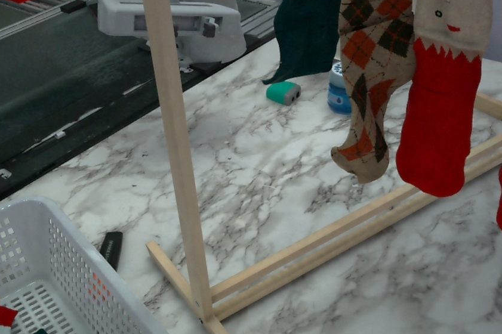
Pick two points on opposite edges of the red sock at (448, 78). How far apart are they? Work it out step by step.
True size ≈ 6.7 cm
Edge pixels: (414, 73), (479, 83)
Size in pixels = √((479 - 414)² + (83 - 73)²) = 66 px
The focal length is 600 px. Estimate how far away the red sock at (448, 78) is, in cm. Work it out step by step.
Depth = focal length · true size / size in pixels = 600 · 6.7 / 66 = 60.9 cm
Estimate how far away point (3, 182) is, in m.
0.923
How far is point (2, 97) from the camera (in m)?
1.175
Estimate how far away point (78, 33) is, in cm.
140.7
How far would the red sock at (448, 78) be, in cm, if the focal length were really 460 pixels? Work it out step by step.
Depth = focal length · true size / size in pixels = 460 · 6.7 / 66 = 46.7 cm
